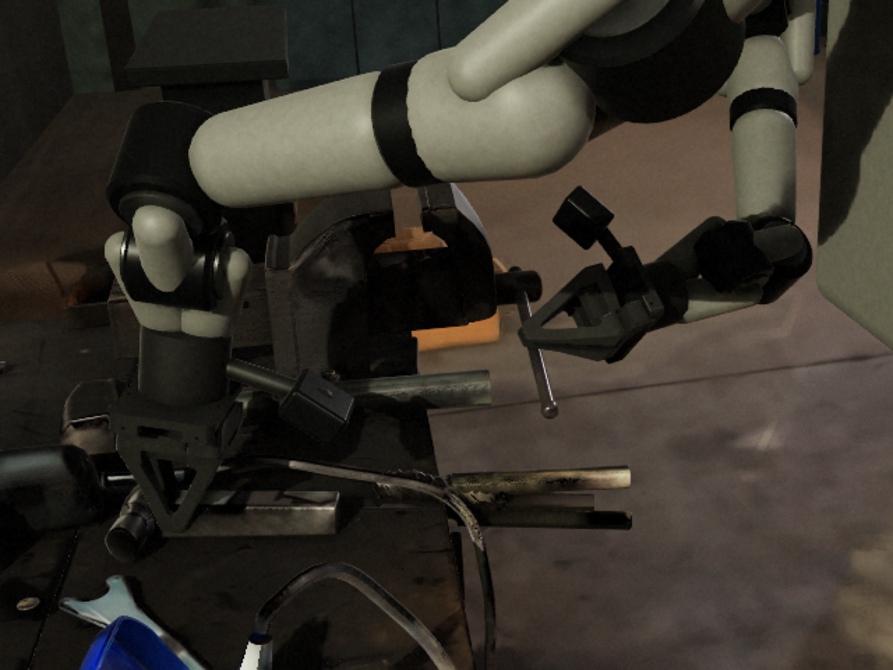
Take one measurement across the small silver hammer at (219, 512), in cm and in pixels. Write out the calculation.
True span ≈ 14.7 cm
Opposite edges: (111, 527), (338, 496)
Span in pixels = √((338 - 111)² + (527 - 496)²) = 229 px
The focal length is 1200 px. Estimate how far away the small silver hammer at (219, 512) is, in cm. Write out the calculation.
Depth = focal length × true span / span in pixels = 1200 × 14.7 / 229 = 77.0 cm
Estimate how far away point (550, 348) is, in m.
0.985
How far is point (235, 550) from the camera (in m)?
0.798
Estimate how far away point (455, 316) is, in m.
1.046
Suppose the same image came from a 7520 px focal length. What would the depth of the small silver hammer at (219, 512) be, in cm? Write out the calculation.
Depth = focal length × true span / span in pixels = 7520 × 14.7 / 229 = 482.7 cm
